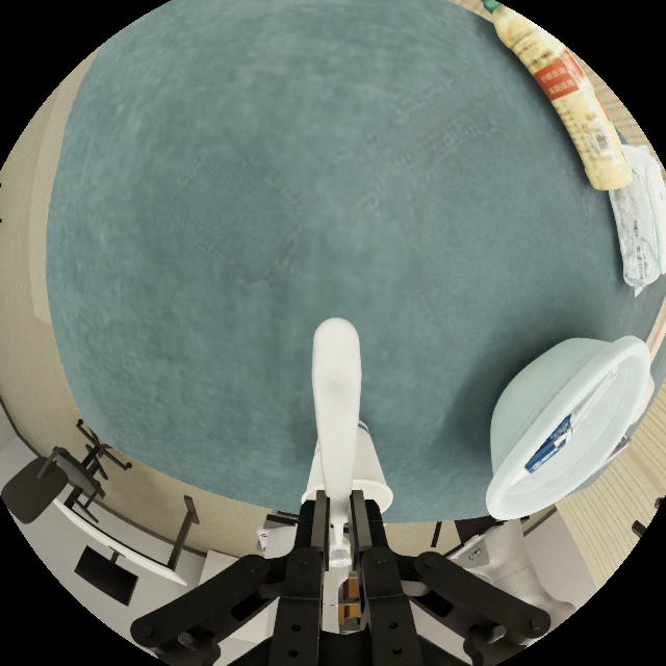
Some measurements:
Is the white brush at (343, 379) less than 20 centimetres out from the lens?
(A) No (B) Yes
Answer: B
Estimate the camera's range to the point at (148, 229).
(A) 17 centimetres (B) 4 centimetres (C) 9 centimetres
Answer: A
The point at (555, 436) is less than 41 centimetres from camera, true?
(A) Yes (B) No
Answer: A
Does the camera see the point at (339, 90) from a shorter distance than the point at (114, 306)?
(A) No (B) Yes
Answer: B
